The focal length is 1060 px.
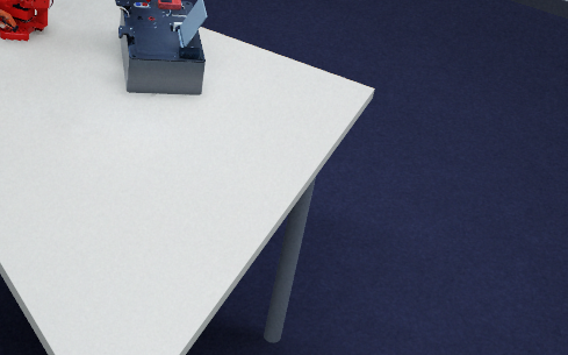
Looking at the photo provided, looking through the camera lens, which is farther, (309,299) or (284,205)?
(309,299)

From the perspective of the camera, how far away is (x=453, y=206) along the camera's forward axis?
3280 mm

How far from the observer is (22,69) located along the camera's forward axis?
2164 millimetres

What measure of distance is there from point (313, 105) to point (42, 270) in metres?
0.760

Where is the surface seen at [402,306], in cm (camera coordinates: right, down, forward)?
(32.2, 35.1, 286.7)

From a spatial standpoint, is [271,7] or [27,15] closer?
[27,15]

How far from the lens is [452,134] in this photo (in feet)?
11.872

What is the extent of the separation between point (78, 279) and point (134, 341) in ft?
0.525

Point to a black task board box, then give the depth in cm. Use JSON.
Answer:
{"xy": [157, 26], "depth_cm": 223.1}

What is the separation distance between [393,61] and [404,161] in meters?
0.651

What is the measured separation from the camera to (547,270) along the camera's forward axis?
3096mm

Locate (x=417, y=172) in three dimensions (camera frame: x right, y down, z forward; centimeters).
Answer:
(42.9, -1.5, 339.8)

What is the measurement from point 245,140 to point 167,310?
1.692 feet

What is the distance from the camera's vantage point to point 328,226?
310.0 cm

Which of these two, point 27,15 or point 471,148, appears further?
point 471,148

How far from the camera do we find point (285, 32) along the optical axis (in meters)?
4.016

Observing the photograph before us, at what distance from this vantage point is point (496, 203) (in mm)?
3332

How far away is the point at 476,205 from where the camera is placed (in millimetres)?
3305
